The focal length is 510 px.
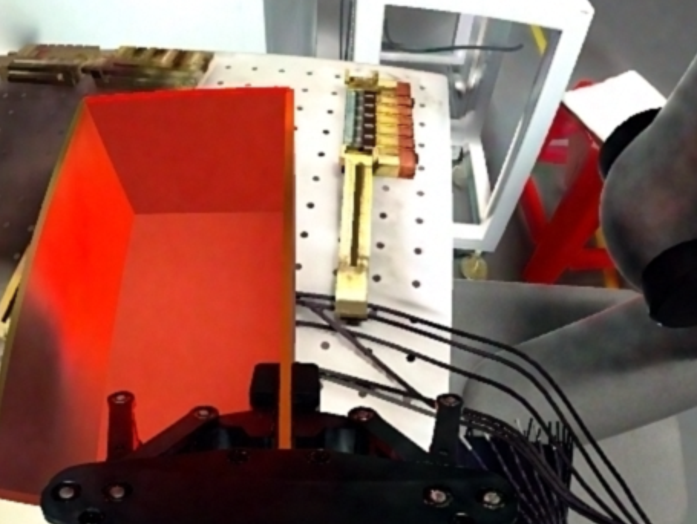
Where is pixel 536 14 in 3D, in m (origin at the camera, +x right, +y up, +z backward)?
(0.279, 0.356, -0.648)

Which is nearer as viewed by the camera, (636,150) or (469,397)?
(636,150)

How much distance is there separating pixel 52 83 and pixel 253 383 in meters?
0.42

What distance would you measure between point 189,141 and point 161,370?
10.3cm

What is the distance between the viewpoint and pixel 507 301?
0.85 meters

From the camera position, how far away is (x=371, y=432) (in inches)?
4.44

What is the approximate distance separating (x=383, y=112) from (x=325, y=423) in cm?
30.6

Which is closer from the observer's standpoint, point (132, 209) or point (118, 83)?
point (132, 209)

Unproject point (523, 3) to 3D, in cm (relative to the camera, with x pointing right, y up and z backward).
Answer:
(25.5, 36.5, -63.7)

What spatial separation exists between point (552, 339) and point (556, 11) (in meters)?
0.47

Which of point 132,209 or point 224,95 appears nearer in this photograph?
point 224,95

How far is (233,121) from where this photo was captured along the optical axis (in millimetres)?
204

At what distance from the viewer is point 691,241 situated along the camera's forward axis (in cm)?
29.3

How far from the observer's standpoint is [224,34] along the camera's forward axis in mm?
726

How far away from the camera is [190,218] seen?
0.26 m

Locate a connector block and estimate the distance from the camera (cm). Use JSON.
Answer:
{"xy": [377, 140], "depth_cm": 36.4}

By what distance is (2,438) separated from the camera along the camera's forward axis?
4.73 inches

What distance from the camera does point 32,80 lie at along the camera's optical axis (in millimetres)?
406

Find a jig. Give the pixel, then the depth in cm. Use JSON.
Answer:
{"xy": [39, 58], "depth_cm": 40.2}
